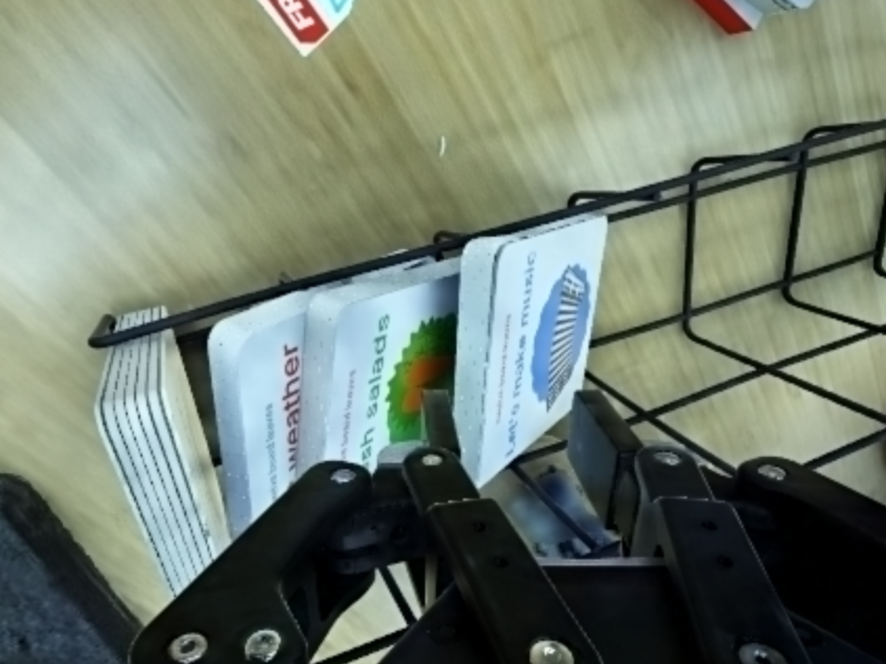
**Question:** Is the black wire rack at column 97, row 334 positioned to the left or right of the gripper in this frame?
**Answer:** left

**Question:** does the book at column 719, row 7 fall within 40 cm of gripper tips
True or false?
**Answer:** true

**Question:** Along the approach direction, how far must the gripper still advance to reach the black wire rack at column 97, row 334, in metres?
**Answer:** 0.021

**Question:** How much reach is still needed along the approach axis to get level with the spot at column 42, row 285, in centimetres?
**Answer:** 5.5

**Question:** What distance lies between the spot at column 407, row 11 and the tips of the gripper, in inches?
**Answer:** 6.2

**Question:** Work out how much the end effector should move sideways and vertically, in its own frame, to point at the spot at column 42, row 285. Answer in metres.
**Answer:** left: 0.158 and up: 0.024

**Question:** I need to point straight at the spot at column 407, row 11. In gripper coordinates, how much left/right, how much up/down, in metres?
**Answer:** left: 0.029 and up: 0.114

